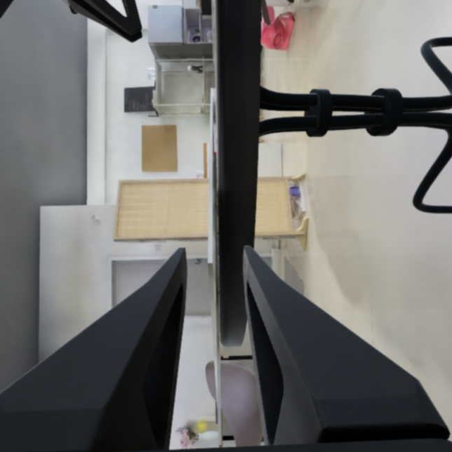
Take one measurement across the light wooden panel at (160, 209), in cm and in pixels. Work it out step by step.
True size ~ 51.9 cm
Opposite edges: (160, 179), (161, 242)
Apparent size = sqrt((161 - 160)**2 + (242 - 179)**2) = 63 px
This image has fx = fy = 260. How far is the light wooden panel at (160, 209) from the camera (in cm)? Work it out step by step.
Distance from the camera = focal length * true size / apparent size = 260 * 51.9 / 63 = 214.2 cm
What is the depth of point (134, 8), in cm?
26.7
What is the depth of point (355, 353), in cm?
5.0
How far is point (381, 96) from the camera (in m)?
0.450
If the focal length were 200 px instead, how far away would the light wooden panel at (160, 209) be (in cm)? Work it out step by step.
Distance from the camera = focal length * true size / apparent size = 200 * 51.9 / 63 = 164.8 cm
